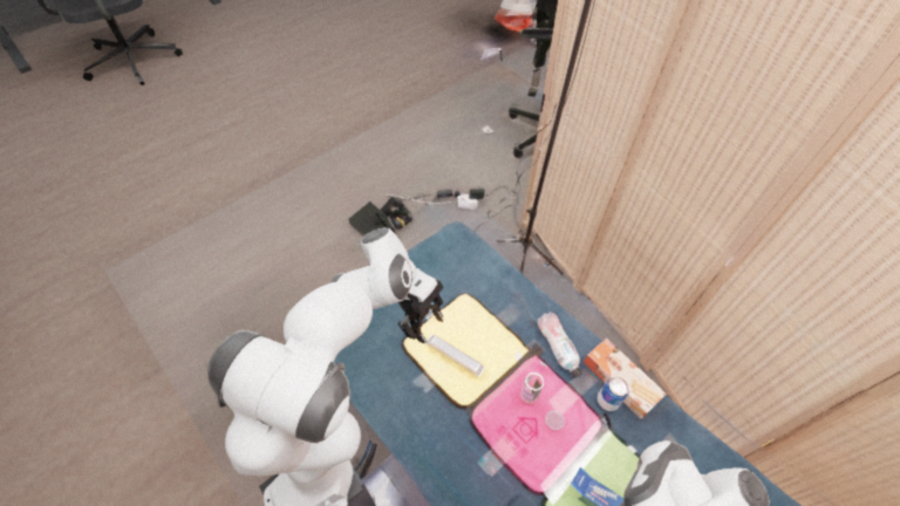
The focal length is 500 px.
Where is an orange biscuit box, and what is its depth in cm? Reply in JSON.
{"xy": [645, 388], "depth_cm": 141.8}
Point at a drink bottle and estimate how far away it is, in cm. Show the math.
Position in the image: (559, 340)
Opposite edges: (544, 313), (574, 368)
Size in pixels = √((574 - 544)² + (368 - 313)²) = 63 px
Real size ≈ 18.4 cm
Depth = focal length · real size / size in pixels = 500 · 18.4 / 63 = 146.0 cm
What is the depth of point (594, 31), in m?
1.679
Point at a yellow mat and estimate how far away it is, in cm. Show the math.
Position in the image: (455, 383)
Opposite edges: (415, 384), (515, 309)
Size in pixels = √((515 - 415)² + (384 - 309)²) = 125 px
Real size ≈ 39.8 cm
Depth = focal length · real size / size in pixels = 500 · 39.8 / 125 = 159.2 cm
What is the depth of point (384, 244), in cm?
111.2
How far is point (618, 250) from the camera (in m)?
2.090
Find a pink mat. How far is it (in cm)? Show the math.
Position in the image: (519, 426)
Opposite edges: (486, 474), (564, 379)
Size in pixels = √((564 - 486)² + (474 - 379)²) = 123 px
Real size ≈ 35.2 cm
Depth = focal length · real size / size in pixels = 500 · 35.2 / 123 = 143.1 cm
